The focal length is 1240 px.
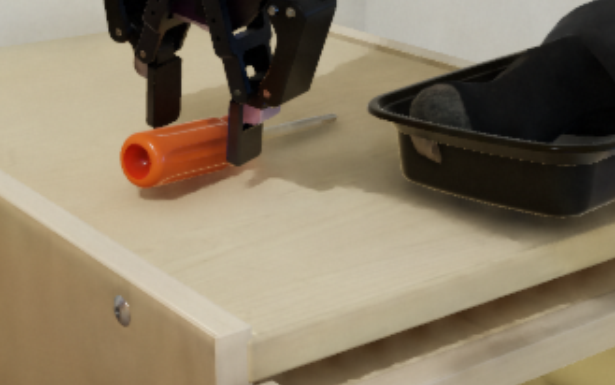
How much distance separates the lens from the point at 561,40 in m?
0.685

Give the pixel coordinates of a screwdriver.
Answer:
(148,148)

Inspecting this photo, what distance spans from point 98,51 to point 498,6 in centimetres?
32.6

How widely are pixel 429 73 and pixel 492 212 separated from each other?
0.278 meters

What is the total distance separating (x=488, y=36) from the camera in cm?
104.3

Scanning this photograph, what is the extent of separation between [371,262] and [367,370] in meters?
0.050

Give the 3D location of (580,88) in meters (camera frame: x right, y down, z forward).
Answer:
(0.147, -0.055, 0.681)

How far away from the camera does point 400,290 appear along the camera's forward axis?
1.789 ft

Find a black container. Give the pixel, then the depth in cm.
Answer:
(531, 180), 61.0 cm

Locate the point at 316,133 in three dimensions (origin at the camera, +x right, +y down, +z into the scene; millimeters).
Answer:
(6, -36, 763)

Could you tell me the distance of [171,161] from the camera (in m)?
0.637

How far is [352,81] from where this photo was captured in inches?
34.61

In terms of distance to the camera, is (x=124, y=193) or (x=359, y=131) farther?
(x=359, y=131)

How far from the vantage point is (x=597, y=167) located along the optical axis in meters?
0.605

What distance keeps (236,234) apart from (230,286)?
62 mm

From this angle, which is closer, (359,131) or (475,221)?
(475,221)

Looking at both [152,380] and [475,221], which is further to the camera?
[475,221]

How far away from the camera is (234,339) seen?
0.495 metres

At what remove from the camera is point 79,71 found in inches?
35.73
